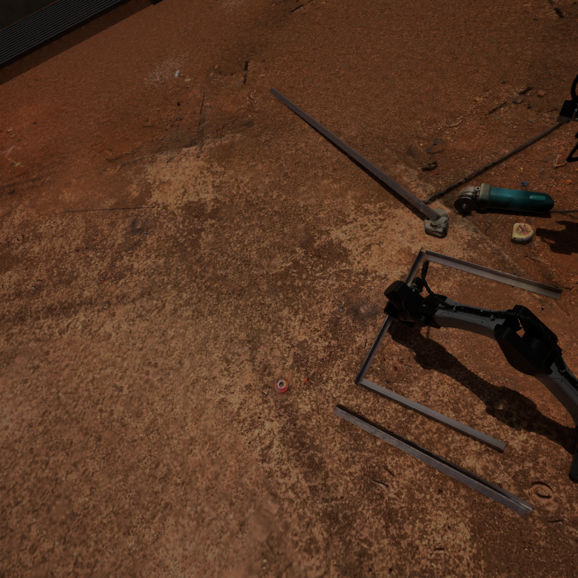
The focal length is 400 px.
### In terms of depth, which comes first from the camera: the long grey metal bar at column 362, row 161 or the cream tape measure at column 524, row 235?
The cream tape measure.

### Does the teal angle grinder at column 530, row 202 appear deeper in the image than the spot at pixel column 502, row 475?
Yes.

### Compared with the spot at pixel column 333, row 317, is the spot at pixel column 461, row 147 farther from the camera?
Yes.

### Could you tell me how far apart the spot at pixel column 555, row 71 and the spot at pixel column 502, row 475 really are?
5.5 ft.

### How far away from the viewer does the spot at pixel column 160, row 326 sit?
5.0 ft.

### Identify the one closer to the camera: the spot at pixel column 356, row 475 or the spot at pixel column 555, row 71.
The spot at pixel column 356, row 475.

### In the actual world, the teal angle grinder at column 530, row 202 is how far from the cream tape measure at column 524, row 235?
0.4 ft.

